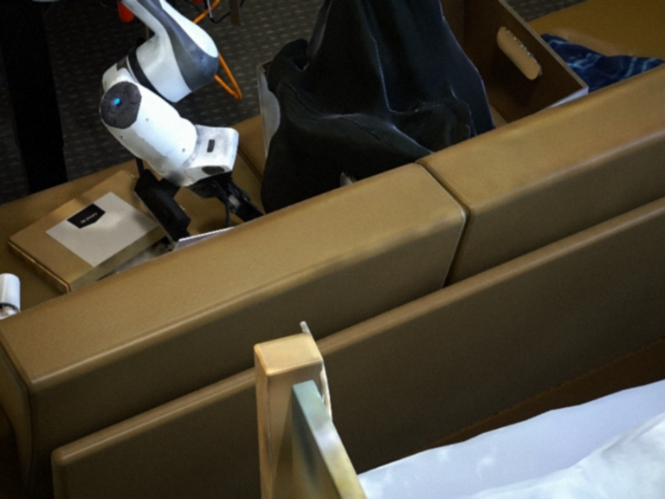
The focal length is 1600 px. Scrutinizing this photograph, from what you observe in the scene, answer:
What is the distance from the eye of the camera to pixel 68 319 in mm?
1858

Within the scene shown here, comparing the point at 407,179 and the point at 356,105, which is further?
the point at 356,105

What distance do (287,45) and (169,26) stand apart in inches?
7.92

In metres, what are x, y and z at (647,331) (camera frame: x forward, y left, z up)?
(2.529, -0.498, -0.130)

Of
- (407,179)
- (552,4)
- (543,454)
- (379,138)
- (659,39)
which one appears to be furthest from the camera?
(552,4)

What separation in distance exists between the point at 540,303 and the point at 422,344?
0.202m

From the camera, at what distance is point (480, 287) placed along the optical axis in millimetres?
2103

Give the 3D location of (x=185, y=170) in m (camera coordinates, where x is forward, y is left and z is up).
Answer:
(2.317, 0.213, 0.115)

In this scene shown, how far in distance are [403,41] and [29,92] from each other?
0.802 metres

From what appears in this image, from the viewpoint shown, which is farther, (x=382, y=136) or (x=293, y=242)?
(x=382, y=136)

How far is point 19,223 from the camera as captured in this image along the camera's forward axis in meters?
2.531

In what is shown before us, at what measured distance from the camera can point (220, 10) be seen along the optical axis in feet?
12.140

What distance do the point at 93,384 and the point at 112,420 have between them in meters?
0.116

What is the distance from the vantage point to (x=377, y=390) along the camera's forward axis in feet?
7.164

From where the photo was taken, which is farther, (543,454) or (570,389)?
(570,389)

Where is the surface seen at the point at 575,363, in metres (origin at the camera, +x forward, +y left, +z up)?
(2.480, -0.377, -0.177)

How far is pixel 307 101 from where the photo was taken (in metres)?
2.317

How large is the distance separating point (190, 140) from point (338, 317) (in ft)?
1.384

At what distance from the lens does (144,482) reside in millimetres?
2043

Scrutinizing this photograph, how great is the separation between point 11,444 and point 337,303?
43.5 centimetres

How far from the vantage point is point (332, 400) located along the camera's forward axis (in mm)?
2138

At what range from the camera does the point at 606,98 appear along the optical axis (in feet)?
7.064

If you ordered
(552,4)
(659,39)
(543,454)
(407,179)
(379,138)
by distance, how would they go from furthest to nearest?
1. (552,4)
2. (659,39)
3. (379,138)
4. (407,179)
5. (543,454)
